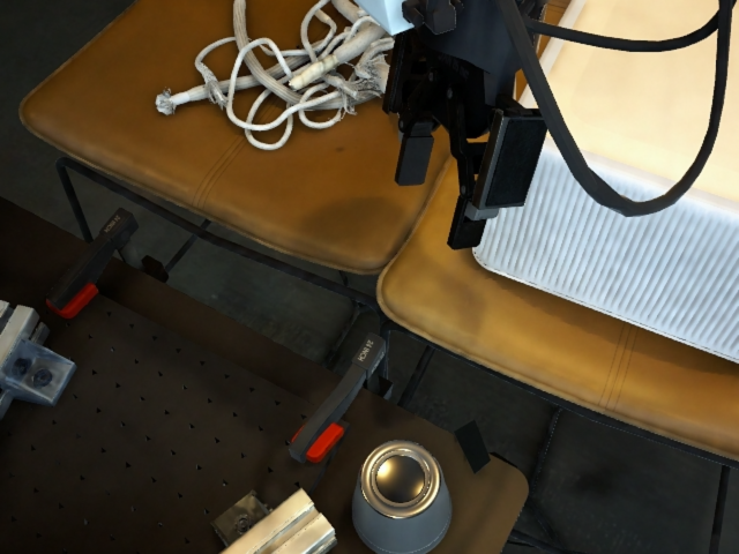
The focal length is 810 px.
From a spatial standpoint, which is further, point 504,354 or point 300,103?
point 300,103

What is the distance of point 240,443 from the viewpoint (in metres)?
0.642

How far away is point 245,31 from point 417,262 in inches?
15.05

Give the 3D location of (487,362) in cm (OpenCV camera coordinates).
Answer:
(10.5, 7.7, 71.9)

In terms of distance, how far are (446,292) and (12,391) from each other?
37.3 centimetres

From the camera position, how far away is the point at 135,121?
2.861ft

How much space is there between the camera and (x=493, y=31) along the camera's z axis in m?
0.437

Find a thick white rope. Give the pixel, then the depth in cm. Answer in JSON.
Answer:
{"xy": [374, 30], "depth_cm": 89.2}

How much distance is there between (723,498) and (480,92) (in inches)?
31.80

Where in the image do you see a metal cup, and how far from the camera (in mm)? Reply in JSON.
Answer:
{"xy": [402, 471], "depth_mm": 565}

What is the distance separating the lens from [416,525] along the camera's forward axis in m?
0.556

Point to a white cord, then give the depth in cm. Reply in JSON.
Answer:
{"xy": [363, 69], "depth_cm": 86.0}

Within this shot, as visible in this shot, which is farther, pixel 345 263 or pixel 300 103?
pixel 300 103

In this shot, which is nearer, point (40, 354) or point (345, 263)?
point (40, 354)

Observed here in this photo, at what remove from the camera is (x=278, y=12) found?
0.972m

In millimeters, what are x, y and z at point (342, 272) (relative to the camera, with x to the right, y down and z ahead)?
(-53, -8, 1581)

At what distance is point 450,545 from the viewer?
1.985ft

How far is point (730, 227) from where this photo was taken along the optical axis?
57.4cm

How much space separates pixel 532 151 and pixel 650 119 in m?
0.217

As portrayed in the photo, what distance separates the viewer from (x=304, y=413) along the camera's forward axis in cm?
65.4
